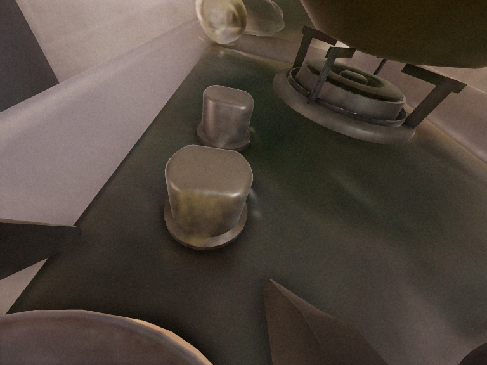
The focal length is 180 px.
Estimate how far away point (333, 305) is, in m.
0.087
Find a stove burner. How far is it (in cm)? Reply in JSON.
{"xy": [348, 80], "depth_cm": 23.0}
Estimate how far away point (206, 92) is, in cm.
12.9
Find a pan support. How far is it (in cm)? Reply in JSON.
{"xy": [422, 74], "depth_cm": 21.3}
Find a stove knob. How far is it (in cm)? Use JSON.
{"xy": [224, 106], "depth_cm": 12.5}
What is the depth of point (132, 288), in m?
0.076
